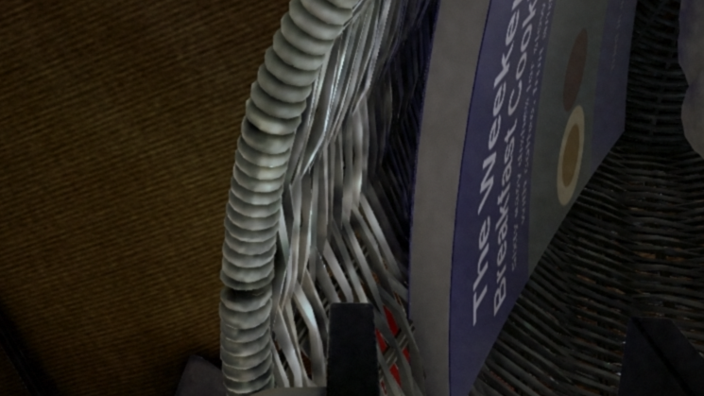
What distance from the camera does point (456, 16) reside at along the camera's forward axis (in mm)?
214

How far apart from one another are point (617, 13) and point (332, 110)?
217mm

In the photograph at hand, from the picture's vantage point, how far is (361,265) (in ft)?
0.79

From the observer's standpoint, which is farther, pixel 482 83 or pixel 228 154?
pixel 228 154

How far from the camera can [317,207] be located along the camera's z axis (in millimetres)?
212

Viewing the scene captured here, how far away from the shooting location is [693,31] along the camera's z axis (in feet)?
1.17

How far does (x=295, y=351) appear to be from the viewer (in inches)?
8.40

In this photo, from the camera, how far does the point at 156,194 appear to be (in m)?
0.48

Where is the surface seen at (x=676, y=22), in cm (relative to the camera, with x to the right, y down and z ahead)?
(14.0, -7.6, 41.6)

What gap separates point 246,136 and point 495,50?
87mm

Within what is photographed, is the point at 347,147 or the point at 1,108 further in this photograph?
the point at 1,108

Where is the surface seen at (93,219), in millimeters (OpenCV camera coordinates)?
(-133, 11, 494)

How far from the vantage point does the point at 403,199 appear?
0.27 meters

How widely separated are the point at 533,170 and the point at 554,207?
41mm

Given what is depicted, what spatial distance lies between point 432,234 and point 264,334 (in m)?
0.07

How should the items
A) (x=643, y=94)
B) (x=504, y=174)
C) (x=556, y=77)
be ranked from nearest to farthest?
(x=504, y=174) → (x=556, y=77) → (x=643, y=94)

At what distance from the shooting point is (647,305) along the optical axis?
14.69 inches

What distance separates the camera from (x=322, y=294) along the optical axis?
9.00 inches

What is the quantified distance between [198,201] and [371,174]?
0.24m

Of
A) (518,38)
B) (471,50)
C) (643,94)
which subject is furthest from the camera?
(643,94)

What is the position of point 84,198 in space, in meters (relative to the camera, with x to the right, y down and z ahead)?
(-0.136, 0.000, 0.489)

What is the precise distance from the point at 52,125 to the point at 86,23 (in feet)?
0.19

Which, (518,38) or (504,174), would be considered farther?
(504,174)
